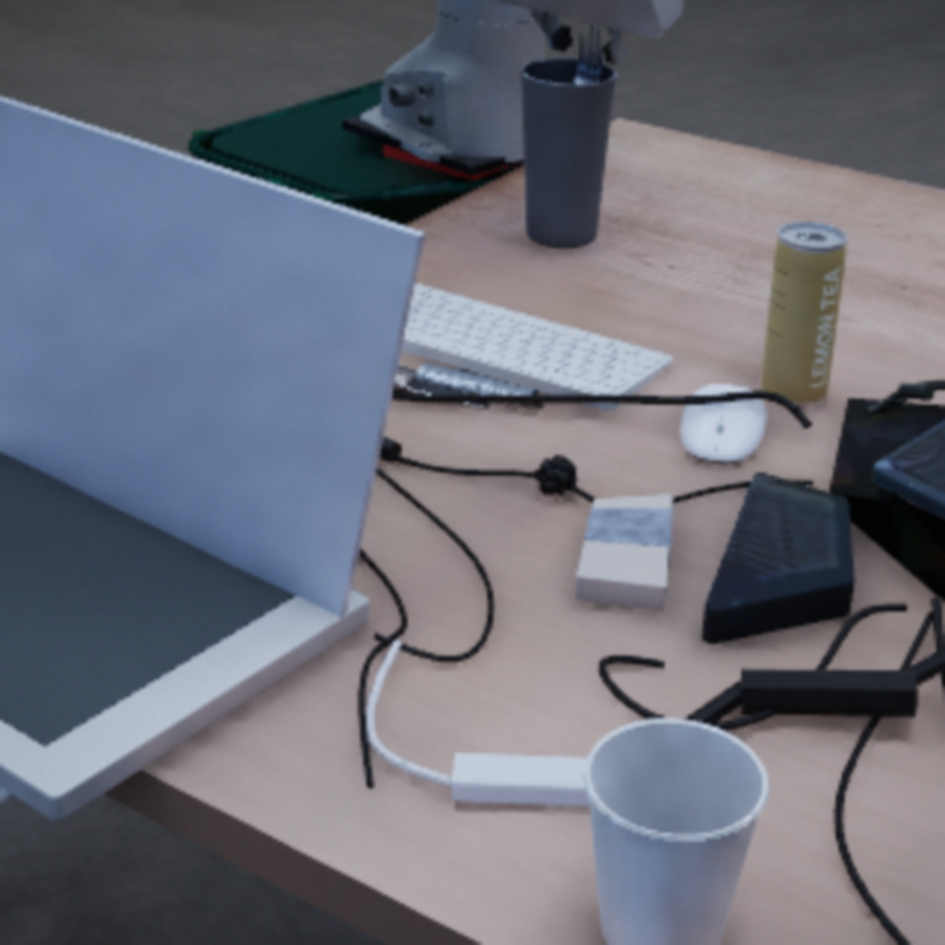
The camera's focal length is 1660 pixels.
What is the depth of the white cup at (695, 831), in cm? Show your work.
True size ≈ 7.0 cm
Endpoints: (594, 831), (753, 831)
Size in the image = 753 - 594 = 159 px
Depth = focal length × true size / size in the image = 1660 × 7.0 / 159 = 73.1 cm
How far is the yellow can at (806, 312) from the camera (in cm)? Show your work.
True size ≈ 5.3 cm
Endpoints: (767, 308), (838, 316)
Size in the image = √((838 - 767)² + (316 - 308)²) = 71 px
Depth = focal length × true size / size in the image = 1660 × 5.3 / 71 = 123.9 cm
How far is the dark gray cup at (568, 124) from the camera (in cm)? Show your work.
True size ≈ 17.4 cm
Endpoints: (568, 59), (568, 247)
Size in the image = 247 - 59 = 188 px
Depth = focal length × true size / size in the image = 1660 × 17.4 / 188 = 153.6 cm
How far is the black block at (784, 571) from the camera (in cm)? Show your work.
True size ≈ 8.3 cm
Endpoints: (723, 553), (853, 592)
Size in the image = √((853 - 723)² + (592 - 553)²) = 136 px
Depth = focal length × true size / size in the image = 1660 × 8.3 / 136 = 101.3 cm
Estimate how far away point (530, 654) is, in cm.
97.9
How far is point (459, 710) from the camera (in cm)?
92.9
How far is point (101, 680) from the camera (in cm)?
90.8
